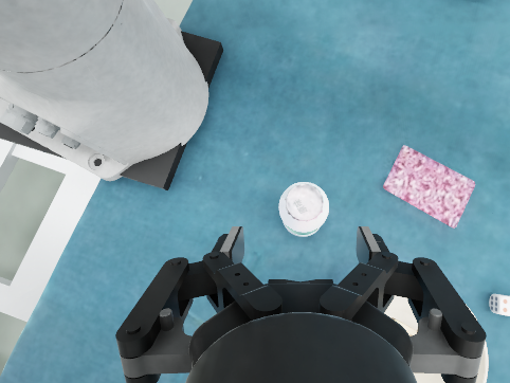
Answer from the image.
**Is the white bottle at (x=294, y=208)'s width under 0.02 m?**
No

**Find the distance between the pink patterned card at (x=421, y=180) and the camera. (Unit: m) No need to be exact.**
0.34 m

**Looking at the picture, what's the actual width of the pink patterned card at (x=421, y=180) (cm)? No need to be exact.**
5 cm

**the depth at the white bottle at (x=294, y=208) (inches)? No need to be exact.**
9 in

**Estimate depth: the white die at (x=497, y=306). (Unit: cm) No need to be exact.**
30 cm

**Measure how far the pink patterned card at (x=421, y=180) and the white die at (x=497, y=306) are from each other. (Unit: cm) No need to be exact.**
14 cm

